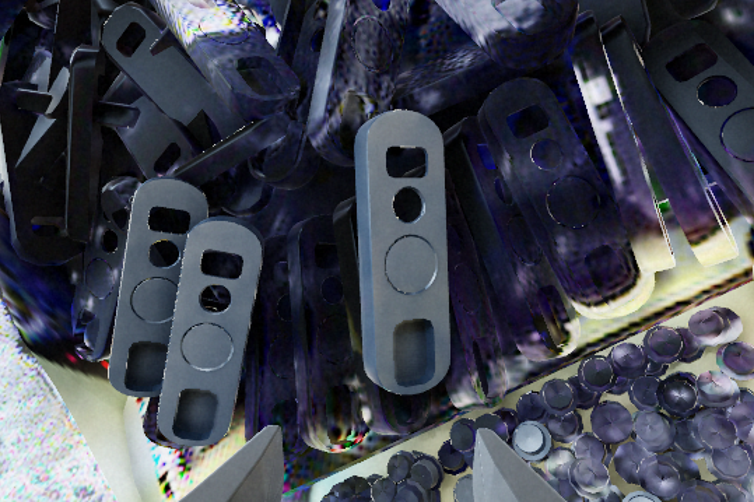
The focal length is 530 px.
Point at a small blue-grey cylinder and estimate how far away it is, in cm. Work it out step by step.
Location: (533, 441)
Opposite edges: (531, 420), (531, 461)
Size in pixels = 461 - 420 = 41 px
Actual size ~ 1.3 cm
Distance = focal length * actual size / size in pixels = 530 * 1.3 / 41 = 16.8 cm
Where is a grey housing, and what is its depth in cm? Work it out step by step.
Location: (392, 360)
Opposite edges: (397, 110), (409, 394)
Size in pixels = sqrt((409 - 397)**2 + (394 - 110)**2) = 284 px
Actual size ~ 9.1 cm
Distance = focal length * actual size / size in pixels = 530 * 9.1 / 284 = 17.0 cm
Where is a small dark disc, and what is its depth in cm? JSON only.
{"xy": [593, 368], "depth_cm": 17.8}
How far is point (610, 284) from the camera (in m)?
0.183
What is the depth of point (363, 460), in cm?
21.0
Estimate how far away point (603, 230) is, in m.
0.181
